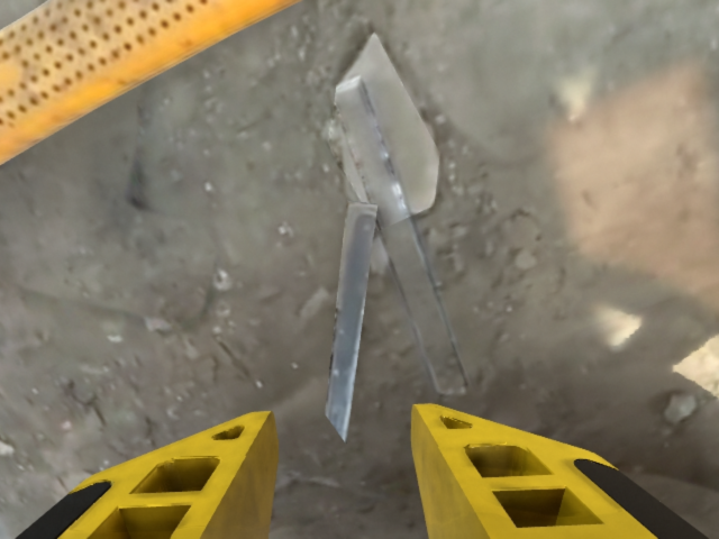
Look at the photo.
> Say the depth of the flat grey slab located at 375,108. In cm, please. Digits only.
13.6
> Depth difference? the grey blade located at 339,389 vs. pixel 34,84. In cm, please. Digits only.
6.0
> how much deeper in the frame is pixel 356,215 than pixel 454,436
In cm, please. Digits only.
7.2
